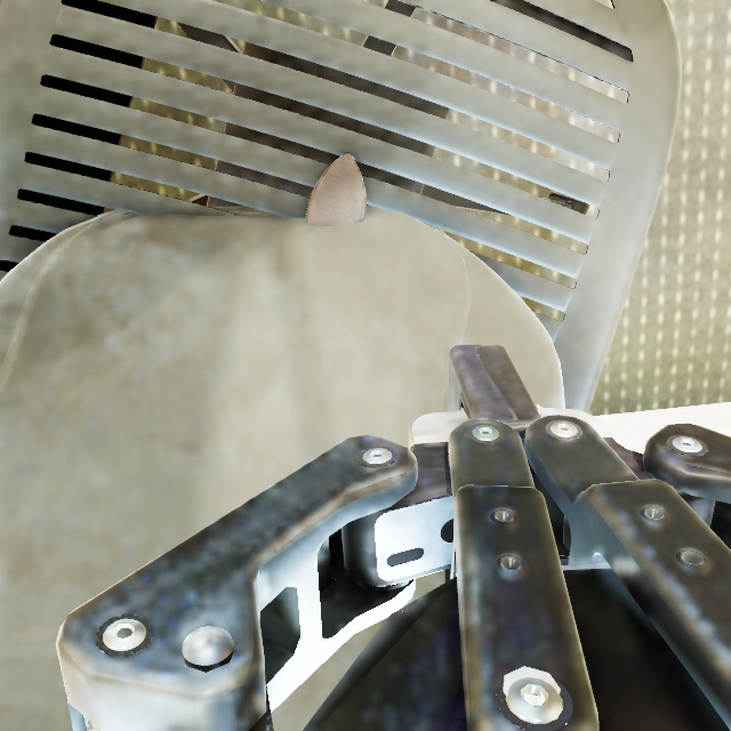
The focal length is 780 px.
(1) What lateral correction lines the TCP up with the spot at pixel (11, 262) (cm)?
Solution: 24.2 cm left
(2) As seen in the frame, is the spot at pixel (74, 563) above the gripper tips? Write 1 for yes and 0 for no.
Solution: 0
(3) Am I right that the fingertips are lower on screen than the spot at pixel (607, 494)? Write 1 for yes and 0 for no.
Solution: 0
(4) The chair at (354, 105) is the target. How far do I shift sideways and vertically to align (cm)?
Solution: 1.5 cm left; 2.3 cm up
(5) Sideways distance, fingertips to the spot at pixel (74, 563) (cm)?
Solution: 14.7 cm left
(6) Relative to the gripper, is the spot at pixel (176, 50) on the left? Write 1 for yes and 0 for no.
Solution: 1
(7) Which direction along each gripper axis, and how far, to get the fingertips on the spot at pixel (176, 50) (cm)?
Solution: 12.0 cm left; 5.4 cm up; 34.5 cm forward
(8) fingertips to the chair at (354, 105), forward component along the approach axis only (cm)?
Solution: about 34.5 cm
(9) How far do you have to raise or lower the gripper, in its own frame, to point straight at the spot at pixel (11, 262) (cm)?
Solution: 7.6 cm down
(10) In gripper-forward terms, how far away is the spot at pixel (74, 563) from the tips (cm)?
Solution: about 12.8 cm
